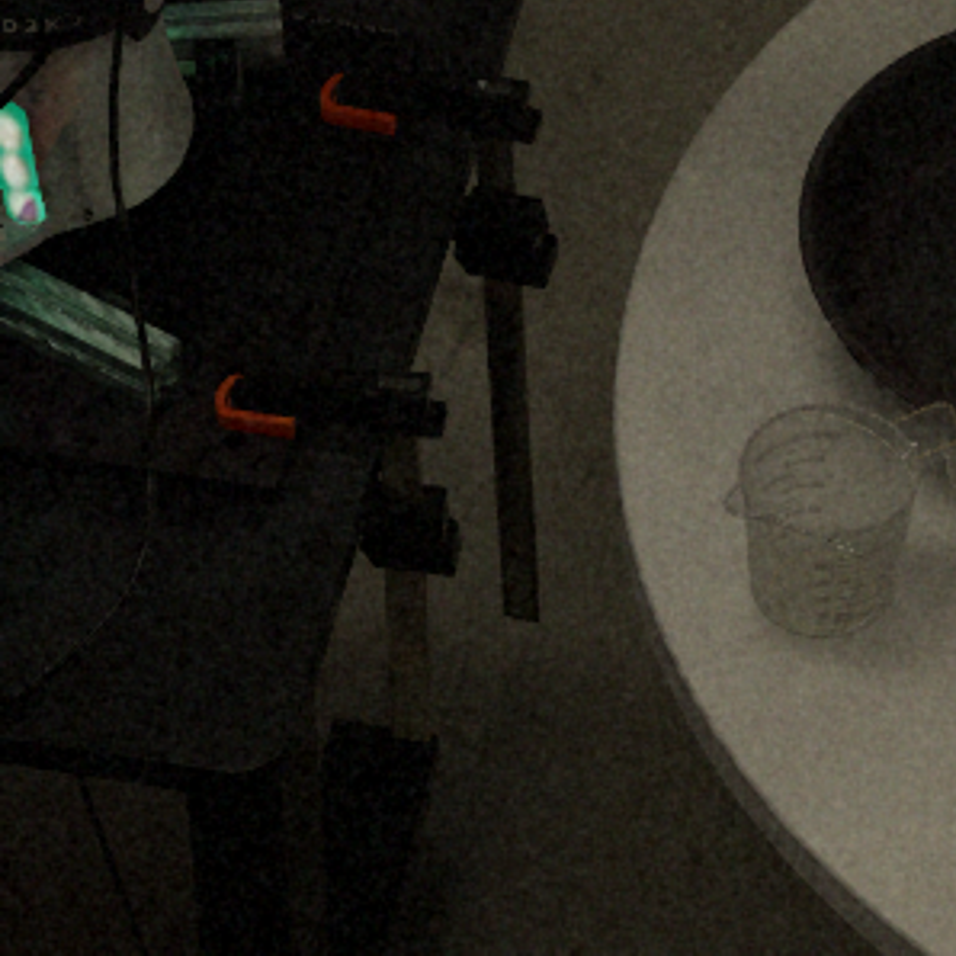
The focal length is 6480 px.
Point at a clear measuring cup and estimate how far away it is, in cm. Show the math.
Position in the image: (842, 514)
Opposite edges: (853, 408), (853, 634)
Apparent size = 634 - 408 = 226 px
Physical size ~ 10.5 cm
Depth = focal length * physical size / apparent size = 6480 * 10.5 / 226 = 301.1 cm
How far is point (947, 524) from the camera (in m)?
3.067
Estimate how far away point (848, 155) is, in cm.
317.7
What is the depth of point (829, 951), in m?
3.808
